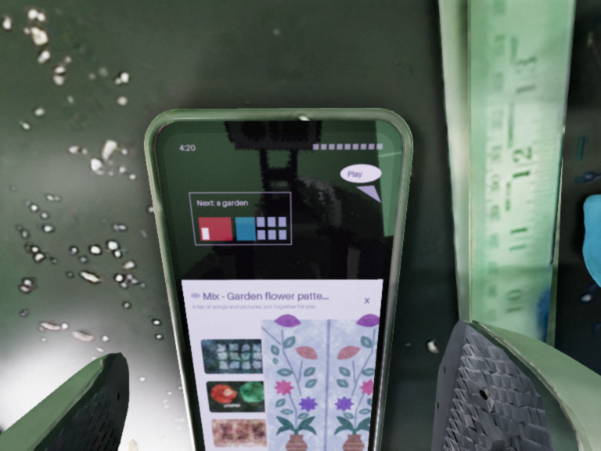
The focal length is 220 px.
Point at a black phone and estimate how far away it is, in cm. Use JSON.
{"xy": [279, 236], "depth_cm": 6.9}
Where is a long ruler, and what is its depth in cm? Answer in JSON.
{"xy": [455, 101], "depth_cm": 6.7}
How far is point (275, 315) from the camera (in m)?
0.076
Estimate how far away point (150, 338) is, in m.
0.090
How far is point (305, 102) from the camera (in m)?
0.070
